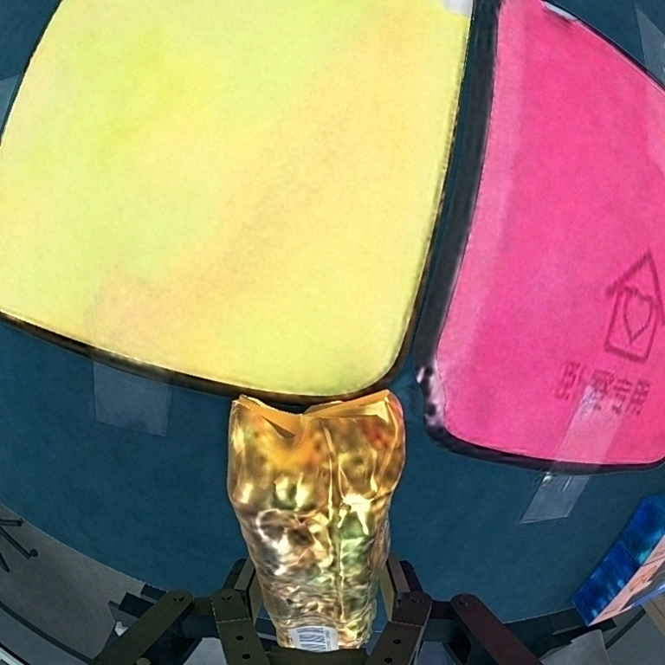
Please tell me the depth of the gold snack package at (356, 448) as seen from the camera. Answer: 0.104m
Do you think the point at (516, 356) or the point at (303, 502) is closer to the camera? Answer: the point at (303, 502)
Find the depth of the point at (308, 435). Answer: 0.109m
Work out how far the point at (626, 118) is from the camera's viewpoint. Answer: 0.129m
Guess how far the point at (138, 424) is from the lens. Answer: 0.172m
